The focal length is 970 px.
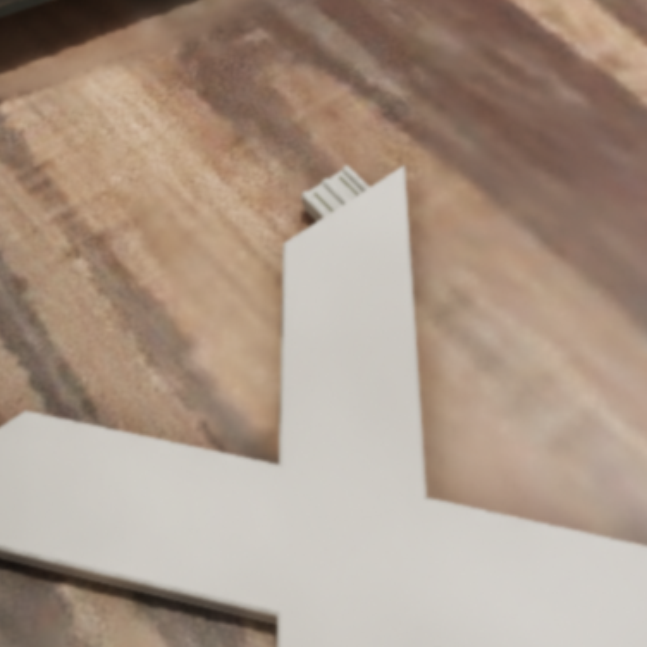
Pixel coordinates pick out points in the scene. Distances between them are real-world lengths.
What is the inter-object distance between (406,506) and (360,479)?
0.012 metres

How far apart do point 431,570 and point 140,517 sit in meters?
0.063

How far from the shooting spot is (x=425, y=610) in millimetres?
191

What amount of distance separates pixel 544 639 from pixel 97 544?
9.5 cm

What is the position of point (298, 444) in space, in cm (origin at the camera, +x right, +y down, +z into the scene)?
(-0.5, 2.7, 21.4)

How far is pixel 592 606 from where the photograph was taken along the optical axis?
0.187 meters

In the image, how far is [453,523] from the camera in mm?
200

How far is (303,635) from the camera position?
0.192m

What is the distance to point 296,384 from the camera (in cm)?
22.2

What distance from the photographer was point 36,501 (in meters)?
0.214

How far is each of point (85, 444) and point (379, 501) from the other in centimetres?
6.7

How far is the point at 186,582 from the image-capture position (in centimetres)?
20.0

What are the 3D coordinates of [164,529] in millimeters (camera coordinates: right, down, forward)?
(-33, 44, 207)

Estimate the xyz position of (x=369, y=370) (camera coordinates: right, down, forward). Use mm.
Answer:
(11, 11, 222)

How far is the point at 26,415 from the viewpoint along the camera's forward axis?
22.6cm

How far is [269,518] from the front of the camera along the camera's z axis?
206 millimetres
